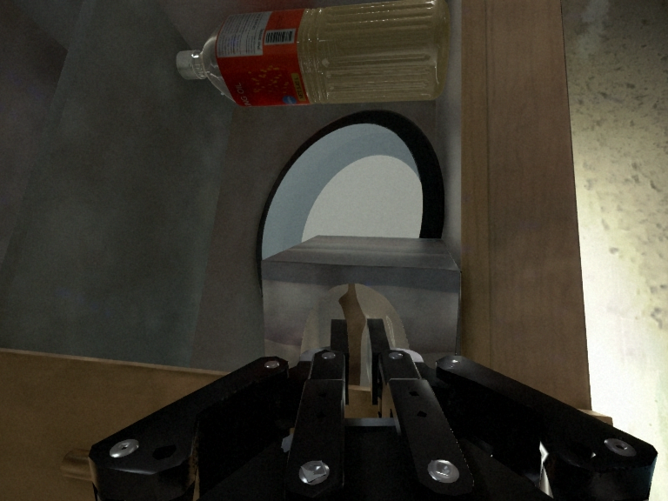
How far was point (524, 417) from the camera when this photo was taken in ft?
0.321

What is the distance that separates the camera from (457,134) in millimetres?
261

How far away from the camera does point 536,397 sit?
0.102 m

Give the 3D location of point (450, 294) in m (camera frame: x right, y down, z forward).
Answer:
(0.062, 0.023, 0.193)

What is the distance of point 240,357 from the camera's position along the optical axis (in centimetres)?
50.9

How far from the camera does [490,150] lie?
0.230 meters

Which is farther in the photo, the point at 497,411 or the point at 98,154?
the point at 98,154

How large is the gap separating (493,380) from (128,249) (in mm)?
399

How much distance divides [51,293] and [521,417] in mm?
365

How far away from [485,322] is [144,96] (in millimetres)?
424

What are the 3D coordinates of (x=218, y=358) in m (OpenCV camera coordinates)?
(-0.160, 0.151, 0.515)

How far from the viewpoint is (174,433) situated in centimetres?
8.9

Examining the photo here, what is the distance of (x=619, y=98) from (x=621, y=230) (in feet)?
0.633

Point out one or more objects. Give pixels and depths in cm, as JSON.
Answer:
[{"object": "bottle", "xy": [280, 64], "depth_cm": 37.3}]

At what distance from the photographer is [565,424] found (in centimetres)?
9.0

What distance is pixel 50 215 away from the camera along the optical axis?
0.314 m

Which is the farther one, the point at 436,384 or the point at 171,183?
the point at 171,183

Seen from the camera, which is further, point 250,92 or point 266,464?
point 250,92
